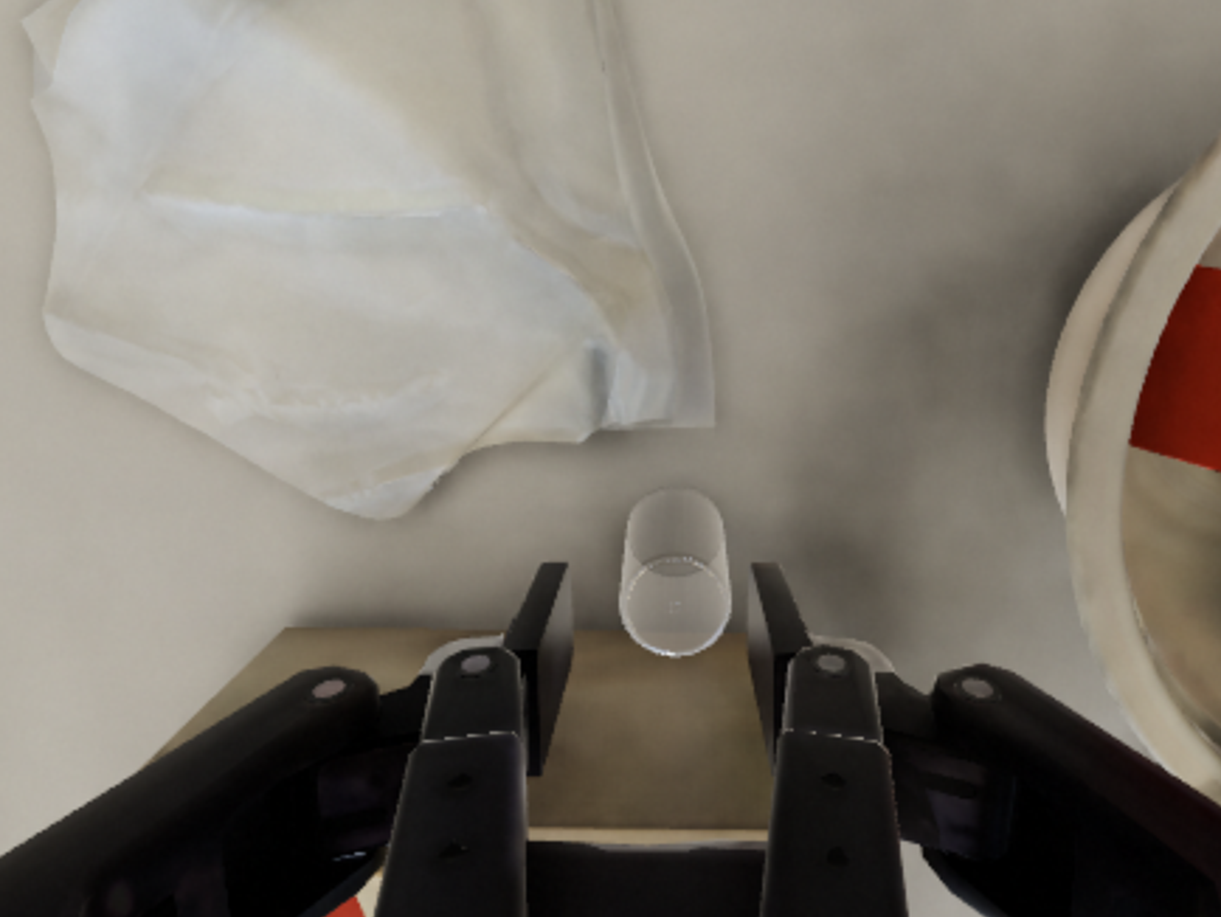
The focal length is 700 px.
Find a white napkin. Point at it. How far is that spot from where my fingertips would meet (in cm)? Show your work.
Where the fingertips would meet: pixel (659, 601), depth ~ 14.6 cm
White napkin: pixel (313, 232), depth ~ 14.8 cm
Ahead = object depth - fingertip depth = 14.8 - 14.6 = 0.2 cm
Right of the fingertips ~ -7.3 cm
Down from the fingertips ~ -7.7 cm
Straight-line distance = sqrt(ahead**2 + right**2 + down**2) = sqrt(0.2**2 + (-7.3)**2 + (-7.7)**2) = 10.6 cm
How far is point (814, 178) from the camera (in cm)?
15.2
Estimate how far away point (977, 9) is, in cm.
14.6
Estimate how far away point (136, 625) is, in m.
0.17
